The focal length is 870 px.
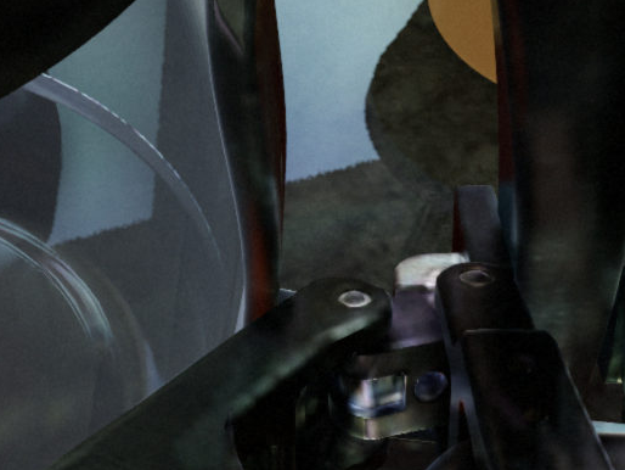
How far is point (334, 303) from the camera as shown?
4.77 inches

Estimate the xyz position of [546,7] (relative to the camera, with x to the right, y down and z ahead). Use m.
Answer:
(0.024, -0.023, 0.089)

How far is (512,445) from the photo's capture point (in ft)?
0.28

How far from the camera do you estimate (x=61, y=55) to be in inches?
2.73

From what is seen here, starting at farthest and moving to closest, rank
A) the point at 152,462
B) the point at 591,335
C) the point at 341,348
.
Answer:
1. the point at 591,335
2. the point at 341,348
3. the point at 152,462

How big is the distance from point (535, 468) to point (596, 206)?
0.04 meters

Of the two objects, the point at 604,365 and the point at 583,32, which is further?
the point at 604,365

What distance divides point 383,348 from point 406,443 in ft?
0.18

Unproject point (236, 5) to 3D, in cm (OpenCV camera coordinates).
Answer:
(-0.8, -2.3, 8.8)

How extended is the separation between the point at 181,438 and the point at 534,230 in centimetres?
5.5

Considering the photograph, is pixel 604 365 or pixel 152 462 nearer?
pixel 152 462

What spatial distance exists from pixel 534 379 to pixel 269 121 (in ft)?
0.15

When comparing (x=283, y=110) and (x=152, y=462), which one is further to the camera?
(x=283, y=110)

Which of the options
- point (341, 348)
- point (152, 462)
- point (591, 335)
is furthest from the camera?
point (591, 335)

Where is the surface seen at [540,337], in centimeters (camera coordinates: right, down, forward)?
(2.7, 1.2, 10.2)

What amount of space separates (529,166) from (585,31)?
2.1cm

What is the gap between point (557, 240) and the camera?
0.12 m

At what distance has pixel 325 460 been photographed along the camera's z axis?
125 mm

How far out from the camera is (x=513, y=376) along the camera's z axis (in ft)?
0.31

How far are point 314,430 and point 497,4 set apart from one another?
0.07m

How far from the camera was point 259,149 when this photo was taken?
0.10m

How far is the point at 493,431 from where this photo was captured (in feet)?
0.28

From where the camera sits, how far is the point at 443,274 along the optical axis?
12.7 cm
